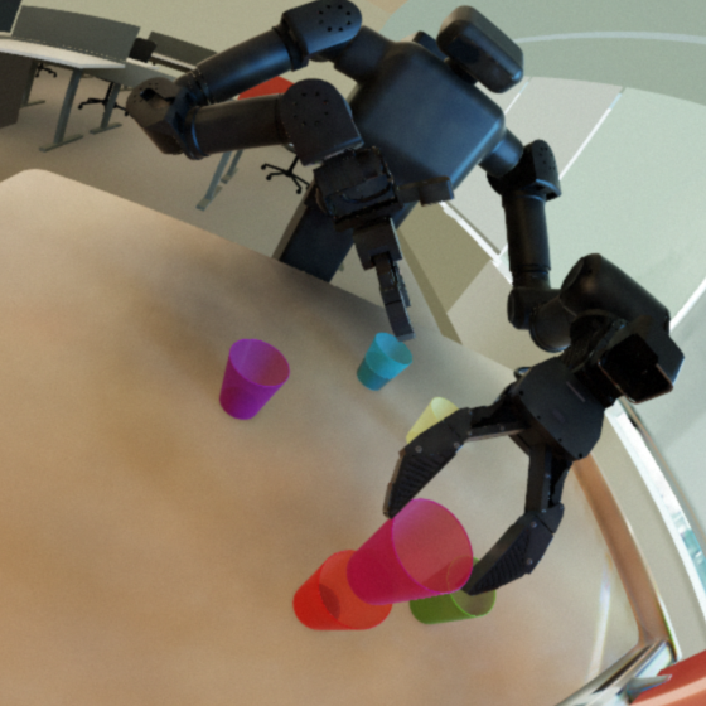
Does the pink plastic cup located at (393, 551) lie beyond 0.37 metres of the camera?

No.

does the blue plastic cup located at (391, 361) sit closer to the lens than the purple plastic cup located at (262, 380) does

No.

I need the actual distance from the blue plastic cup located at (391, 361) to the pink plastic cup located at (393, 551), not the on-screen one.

Approximately 0.397 metres.

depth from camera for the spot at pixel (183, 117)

Approximately 0.393 metres.

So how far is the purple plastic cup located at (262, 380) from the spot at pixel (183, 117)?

Approximately 0.380 metres.

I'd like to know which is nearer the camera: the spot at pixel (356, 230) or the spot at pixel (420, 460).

The spot at pixel (420, 460).

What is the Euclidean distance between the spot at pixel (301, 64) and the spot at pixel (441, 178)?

Approximately 0.309 metres.

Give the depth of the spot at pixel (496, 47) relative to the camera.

Approximately 0.390 metres.

